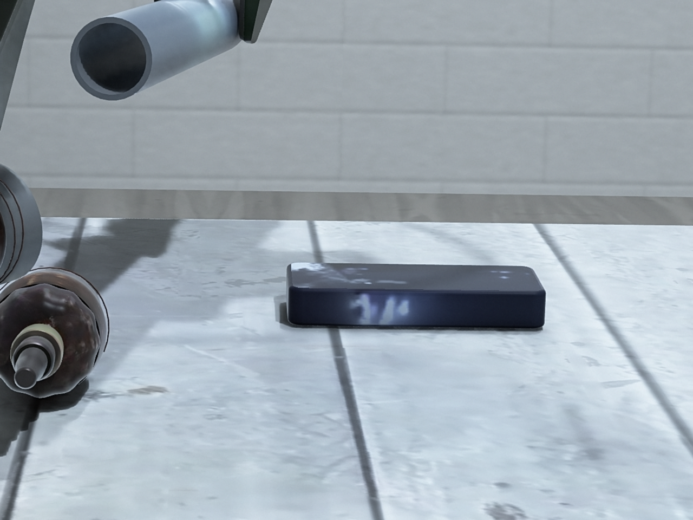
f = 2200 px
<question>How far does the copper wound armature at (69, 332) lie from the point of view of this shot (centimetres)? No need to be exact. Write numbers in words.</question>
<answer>sixty-three centimetres</answer>
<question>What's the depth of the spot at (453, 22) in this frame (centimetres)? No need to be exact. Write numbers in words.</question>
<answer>two hundred forty-seven centimetres</answer>
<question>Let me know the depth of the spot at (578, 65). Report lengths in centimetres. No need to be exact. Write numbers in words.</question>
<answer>two hundred forty-nine centimetres</answer>
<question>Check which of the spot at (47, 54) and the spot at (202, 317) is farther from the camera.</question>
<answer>the spot at (47, 54)</answer>
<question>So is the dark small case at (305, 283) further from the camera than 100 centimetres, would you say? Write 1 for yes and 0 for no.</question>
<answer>0</answer>
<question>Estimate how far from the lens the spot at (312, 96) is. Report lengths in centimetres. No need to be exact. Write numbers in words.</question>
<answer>two hundred forty-eight centimetres</answer>
